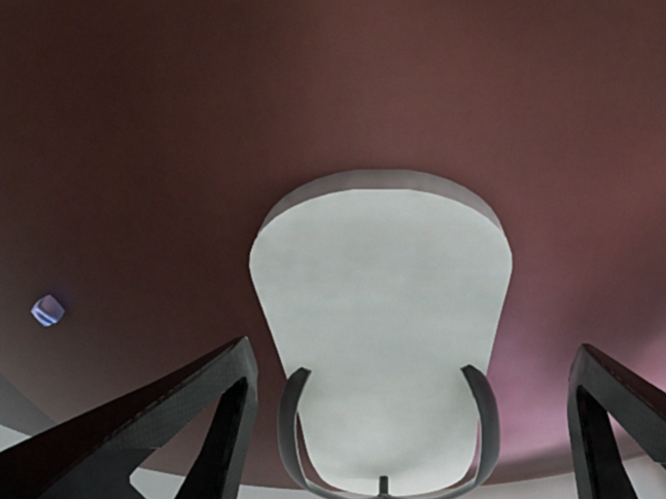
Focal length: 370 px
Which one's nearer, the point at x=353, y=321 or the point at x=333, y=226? the point at x=333, y=226
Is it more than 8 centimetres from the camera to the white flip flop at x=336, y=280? yes
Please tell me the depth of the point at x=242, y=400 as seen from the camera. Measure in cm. 9.8 centimetres
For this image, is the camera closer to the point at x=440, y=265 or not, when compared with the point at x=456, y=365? yes
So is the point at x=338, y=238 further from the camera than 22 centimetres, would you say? no
